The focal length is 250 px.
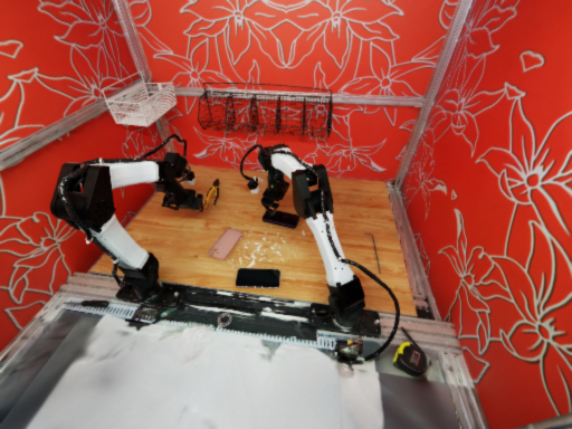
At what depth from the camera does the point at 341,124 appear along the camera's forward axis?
114.5cm

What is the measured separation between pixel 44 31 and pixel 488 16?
4.104 ft

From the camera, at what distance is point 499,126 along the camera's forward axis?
61.1 cm

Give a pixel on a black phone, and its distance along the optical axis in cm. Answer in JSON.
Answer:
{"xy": [292, 218], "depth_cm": 104.5}

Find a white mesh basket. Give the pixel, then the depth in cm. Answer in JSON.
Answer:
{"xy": [139, 116], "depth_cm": 99.9}

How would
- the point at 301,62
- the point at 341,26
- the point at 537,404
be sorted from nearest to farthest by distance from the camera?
the point at 537,404 → the point at 341,26 → the point at 301,62

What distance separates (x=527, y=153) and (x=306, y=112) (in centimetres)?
80.4

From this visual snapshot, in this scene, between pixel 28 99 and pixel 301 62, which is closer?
pixel 28 99

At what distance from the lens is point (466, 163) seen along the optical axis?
735 mm

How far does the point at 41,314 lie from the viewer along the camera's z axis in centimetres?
77.2

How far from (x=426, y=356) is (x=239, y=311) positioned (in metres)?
0.521

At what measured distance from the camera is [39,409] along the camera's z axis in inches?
23.13

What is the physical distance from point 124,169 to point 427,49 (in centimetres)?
107.8

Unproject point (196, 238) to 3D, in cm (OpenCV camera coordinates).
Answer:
(-35.4, 9.5, 98.6)

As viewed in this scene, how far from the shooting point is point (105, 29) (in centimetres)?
90.3

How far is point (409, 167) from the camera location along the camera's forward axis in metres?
1.198

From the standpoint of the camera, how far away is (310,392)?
0.612 metres

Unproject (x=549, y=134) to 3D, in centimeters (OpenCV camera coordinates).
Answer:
(50.2, -15.2, 47.8)

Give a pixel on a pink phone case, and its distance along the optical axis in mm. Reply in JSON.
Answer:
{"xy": [231, 234], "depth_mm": 1001}

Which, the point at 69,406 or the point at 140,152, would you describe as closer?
the point at 69,406
